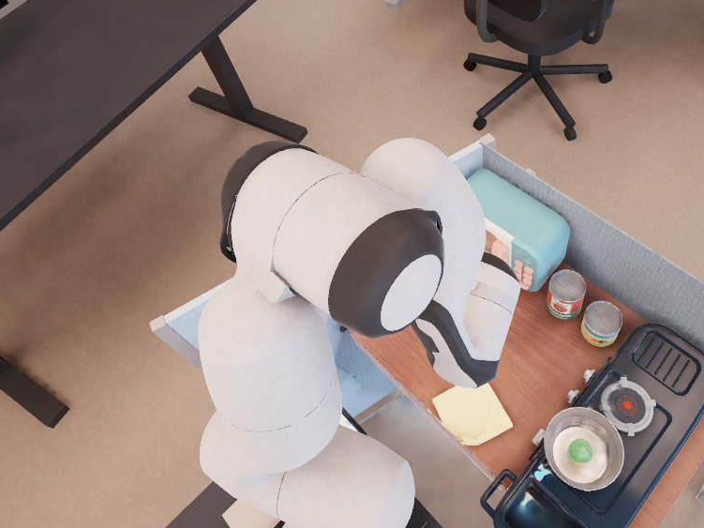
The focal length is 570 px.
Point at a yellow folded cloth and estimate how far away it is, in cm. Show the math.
Pixel: (478, 407)
Edges: (446, 427), (497, 398)
Size in pixels = sqrt((497 - 446)**2 + (427 - 398)**2) = 59 px
Real size ~ 10.2 cm
Distance = focal length * real size / size in pixels = 570 * 10.2 / 59 = 98.5 cm
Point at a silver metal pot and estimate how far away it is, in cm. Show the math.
Pixel: (570, 424)
Edges: (557, 475), (610, 422)
Size in pixels = sqrt((610 - 557)**2 + (475 - 422)**2) = 75 px
Real size ~ 11.7 cm
Distance = focal length * real size / size in pixels = 570 * 11.7 / 75 = 88.9 cm
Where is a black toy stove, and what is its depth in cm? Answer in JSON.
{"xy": [582, 527], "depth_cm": 84.0}
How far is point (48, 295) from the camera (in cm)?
208.9
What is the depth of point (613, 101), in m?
2.37
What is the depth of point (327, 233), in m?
0.42
